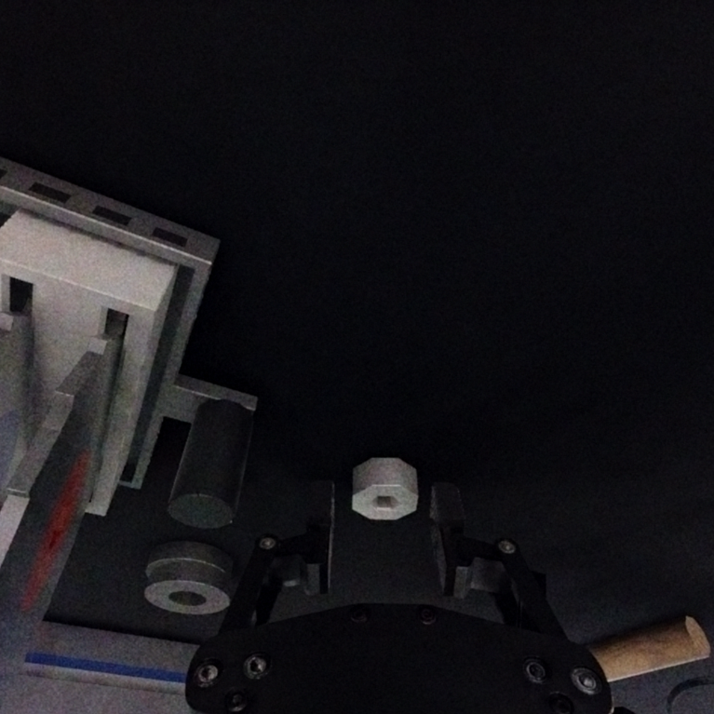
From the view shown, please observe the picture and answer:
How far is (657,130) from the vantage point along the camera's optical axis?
0.103 m

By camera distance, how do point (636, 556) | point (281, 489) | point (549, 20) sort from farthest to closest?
point (636, 556) → point (281, 489) → point (549, 20)

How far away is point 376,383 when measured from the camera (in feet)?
0.505

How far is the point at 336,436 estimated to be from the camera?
172 millimetres

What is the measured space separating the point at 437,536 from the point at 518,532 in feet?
0.224

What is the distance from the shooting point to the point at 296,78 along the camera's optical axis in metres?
0.097

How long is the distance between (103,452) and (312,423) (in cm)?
6.0

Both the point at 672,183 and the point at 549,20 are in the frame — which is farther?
the point at 672,183

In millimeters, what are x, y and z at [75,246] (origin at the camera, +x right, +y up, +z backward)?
(-57, 22, -106)

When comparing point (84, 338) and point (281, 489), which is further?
point (281, 489)

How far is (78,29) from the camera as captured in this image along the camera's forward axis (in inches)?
3.61

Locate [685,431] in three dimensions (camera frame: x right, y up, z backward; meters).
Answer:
(0.105, -0.024, -0.168)

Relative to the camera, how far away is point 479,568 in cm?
15.1

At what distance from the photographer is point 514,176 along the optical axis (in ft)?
0.359

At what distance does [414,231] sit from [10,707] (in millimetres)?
293

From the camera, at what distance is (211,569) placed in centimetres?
22.1

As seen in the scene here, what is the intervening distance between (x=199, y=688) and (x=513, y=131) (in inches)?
5.08
